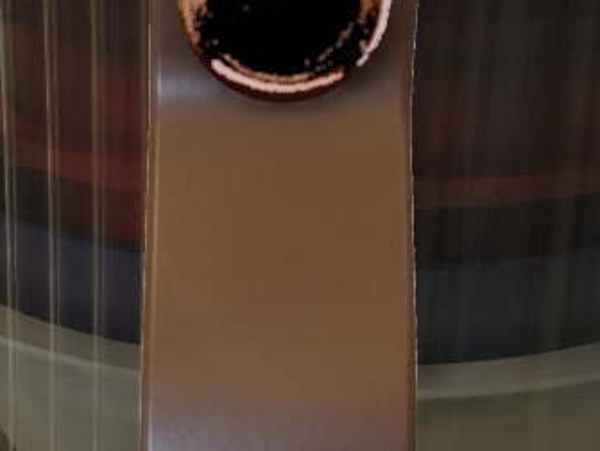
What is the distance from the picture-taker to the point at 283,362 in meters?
0.09

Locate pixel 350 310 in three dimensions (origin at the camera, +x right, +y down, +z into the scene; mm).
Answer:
(4, 6, 93)

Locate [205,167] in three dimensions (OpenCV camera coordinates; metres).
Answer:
(-0.007, -0.004, 0.096)

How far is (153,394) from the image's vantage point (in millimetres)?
91

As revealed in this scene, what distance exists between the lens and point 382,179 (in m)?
0.10

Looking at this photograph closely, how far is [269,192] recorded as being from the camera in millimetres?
96

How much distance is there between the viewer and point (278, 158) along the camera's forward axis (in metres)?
0.10

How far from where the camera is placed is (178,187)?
95 mm

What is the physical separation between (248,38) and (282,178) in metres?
0.01

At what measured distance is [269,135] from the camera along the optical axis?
97mm

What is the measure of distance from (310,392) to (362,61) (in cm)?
2.4

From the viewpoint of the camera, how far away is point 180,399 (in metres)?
0.09

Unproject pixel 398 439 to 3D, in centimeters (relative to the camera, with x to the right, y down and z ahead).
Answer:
(0.7, 1.5, 9.1)

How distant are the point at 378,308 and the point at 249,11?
0.075 feet

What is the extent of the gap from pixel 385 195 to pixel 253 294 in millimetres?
12

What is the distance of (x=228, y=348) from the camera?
92 mm
